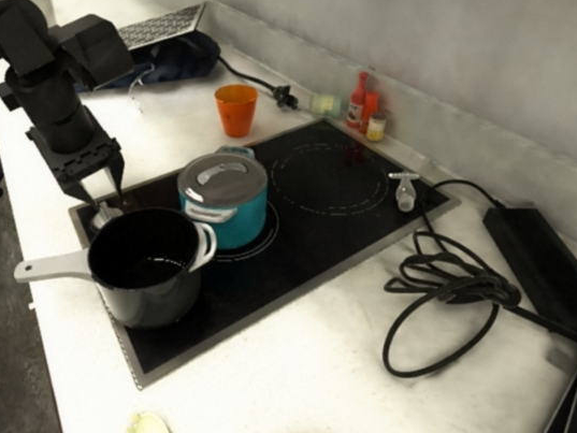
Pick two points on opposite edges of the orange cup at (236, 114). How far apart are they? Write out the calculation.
Actual span ≈ 10.1 cm
Opposite edges: (236, 84), (236, 138)
Span in pixels = 138 − 84 = 54 px
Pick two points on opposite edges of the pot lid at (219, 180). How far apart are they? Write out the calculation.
Actual span ≈ 11.2 cm
Opposite edges: (177, 180), (267, 180)
Span in pixels = 267 − 177 = 90 px
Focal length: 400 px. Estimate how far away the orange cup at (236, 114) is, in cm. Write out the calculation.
Depth = focal length × actual span ÷ span in pixels = 400 × 10.1 ÷ 54 = 74.8 cm
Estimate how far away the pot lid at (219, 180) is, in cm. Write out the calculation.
Depth = focal length × actual span ÷ span in pixels = 400 × 11.2 ÷ 90 = 49.8 cm
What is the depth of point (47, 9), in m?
1.144
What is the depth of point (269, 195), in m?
0.600
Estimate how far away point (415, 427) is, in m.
0.352
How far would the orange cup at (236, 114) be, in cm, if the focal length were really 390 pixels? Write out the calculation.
Depth = focal length × actual span ÷ span in pixels = 390 × 10.1 ÷ 54 = 72.9 cm
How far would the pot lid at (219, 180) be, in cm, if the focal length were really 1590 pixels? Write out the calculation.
Depth = focal length × actual span ÷ span in pixels = 1590 × 11.2 ÷ 90 = 197.9 cm
